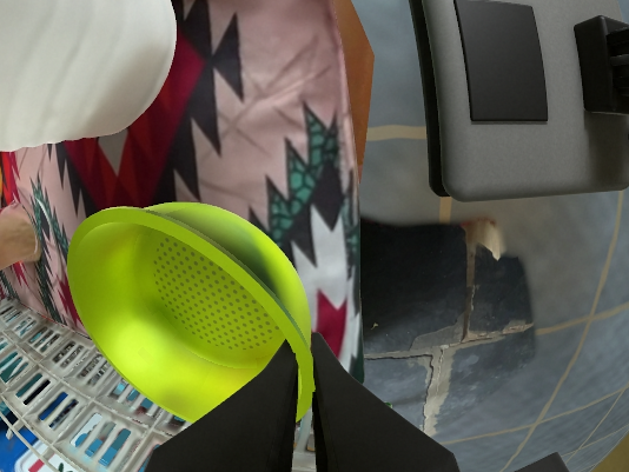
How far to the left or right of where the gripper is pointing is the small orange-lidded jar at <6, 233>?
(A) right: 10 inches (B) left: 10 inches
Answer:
B
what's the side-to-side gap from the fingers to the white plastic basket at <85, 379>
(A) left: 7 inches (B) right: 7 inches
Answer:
A
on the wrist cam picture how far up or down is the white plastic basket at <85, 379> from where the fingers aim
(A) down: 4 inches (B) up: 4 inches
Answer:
A
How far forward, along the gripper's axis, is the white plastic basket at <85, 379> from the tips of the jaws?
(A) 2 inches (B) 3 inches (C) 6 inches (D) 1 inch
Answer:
D
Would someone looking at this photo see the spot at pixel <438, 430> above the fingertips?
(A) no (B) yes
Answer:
A
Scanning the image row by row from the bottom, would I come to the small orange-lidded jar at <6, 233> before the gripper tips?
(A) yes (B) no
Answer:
B
